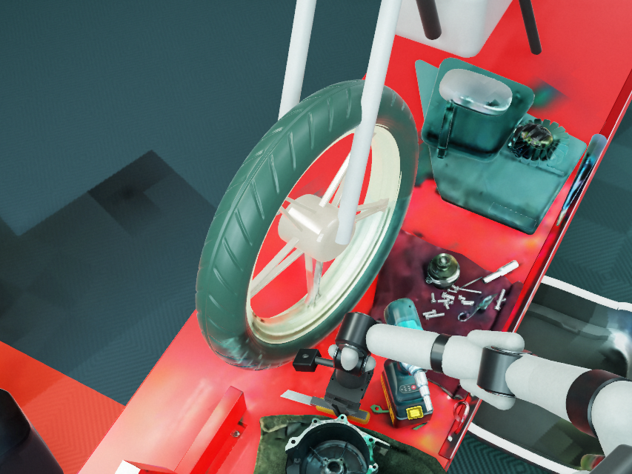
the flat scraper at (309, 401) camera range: 6.2 feet
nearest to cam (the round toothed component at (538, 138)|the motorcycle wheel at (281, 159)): the motorcycle wheel
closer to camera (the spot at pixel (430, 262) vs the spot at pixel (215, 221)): the spot at pixel (215, 221)
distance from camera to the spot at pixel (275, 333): 5.9 feet
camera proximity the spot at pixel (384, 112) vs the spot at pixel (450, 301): the spot at pixel (384, 112)
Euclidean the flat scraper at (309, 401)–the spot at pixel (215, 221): 1.7 feet
